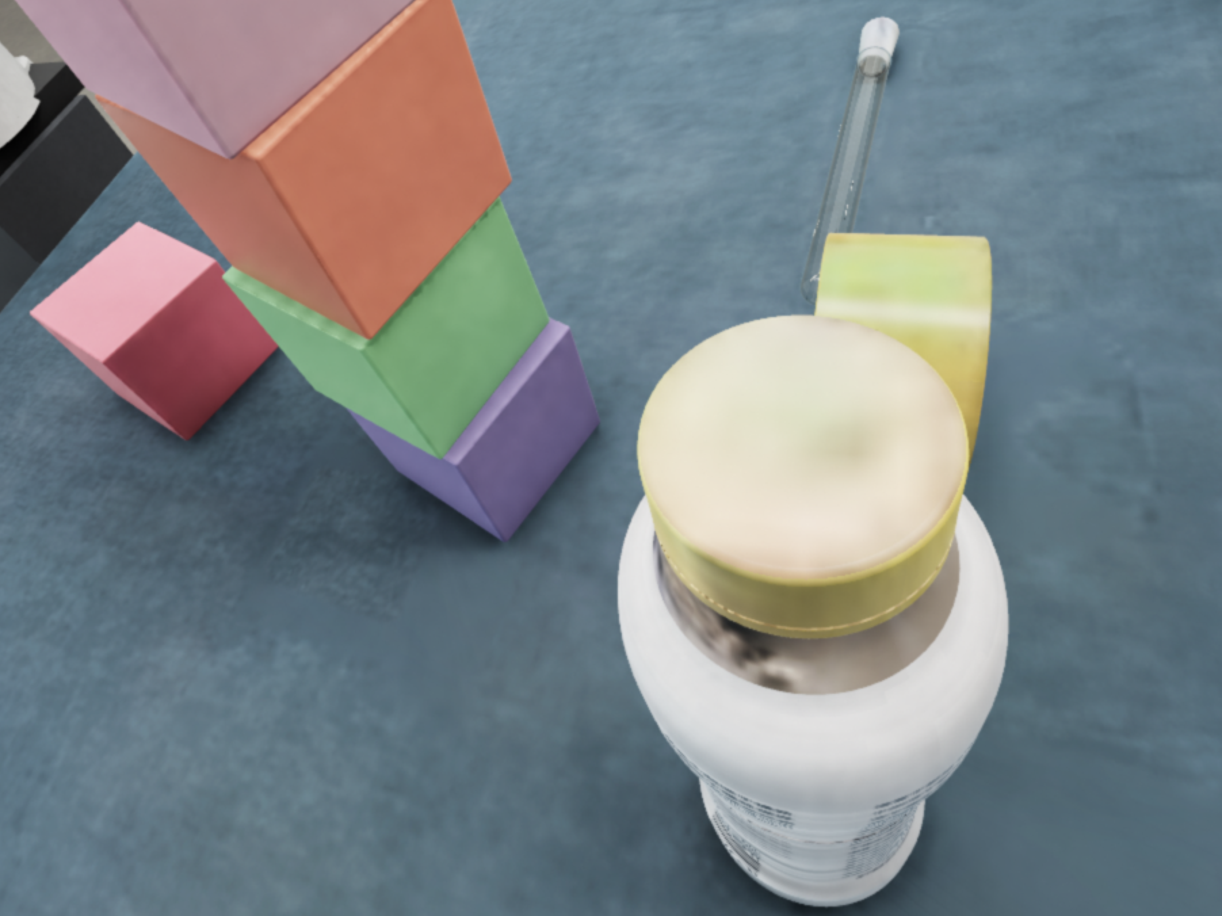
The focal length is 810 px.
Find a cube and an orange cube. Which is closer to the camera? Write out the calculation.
Cube: pixel (145, 293), depth: about 38.7 cm
Orange cube: pixel (369, 151), depth: about 20.6 cm
Compare the depths: 20.6 < 38.7
Answer: orange cube
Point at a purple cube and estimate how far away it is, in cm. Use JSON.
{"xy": [554, 390], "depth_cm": 32.0}
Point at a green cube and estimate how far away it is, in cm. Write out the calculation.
Location: (493, 309)
Endpoints: (300, 371), (544, 308)
Span in pixels = sqrt((544 - 300)^2 + (371 - 308)^2) = 252 px
True span: about 9.3 cm
Depth = focal length * true span / span in pixels = 810 * 9.3 / 252 = 29.9 cm
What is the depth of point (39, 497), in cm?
42.0
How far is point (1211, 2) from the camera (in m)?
0.433
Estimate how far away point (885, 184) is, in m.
0.410
